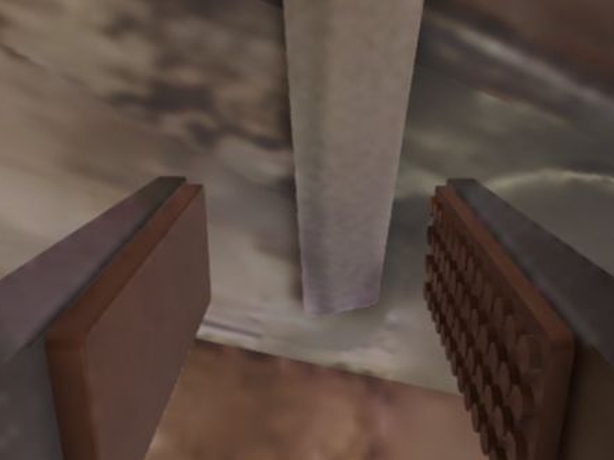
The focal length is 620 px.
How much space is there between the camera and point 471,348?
2.69 inches

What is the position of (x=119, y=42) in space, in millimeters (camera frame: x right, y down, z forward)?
(-39, -39, 133)

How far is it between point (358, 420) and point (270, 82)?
139mm

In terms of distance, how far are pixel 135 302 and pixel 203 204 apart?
0.037 metres

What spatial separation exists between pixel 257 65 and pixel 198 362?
119 mm

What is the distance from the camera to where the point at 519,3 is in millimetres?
137

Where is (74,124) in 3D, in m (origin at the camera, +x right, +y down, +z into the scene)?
(-0.055, -0.025, 0.150)

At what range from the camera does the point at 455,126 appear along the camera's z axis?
147mm

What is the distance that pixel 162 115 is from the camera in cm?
14.7

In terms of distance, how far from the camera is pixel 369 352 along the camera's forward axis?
0.228 meters

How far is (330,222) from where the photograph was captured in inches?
6.64

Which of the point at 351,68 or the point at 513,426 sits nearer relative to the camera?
the point at 513,426

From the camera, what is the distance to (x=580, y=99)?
0.140m

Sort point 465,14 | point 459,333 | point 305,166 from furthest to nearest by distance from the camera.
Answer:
point 305,166 > point 465,14 > point 459,333

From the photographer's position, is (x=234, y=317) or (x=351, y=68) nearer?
(x=351, y=68)

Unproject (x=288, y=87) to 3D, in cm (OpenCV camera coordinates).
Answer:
(-0.4, -3.1, 13.6)

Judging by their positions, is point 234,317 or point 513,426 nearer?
point 513,426

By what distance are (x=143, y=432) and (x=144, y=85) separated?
95 mm

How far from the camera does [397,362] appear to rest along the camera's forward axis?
23.4cm

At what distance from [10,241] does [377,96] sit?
0.382 feet

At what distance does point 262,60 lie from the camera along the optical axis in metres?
0.135

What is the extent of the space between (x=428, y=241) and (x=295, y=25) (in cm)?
5.5

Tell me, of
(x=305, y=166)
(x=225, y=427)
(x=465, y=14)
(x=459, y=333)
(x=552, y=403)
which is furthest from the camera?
(x=225, y=427)
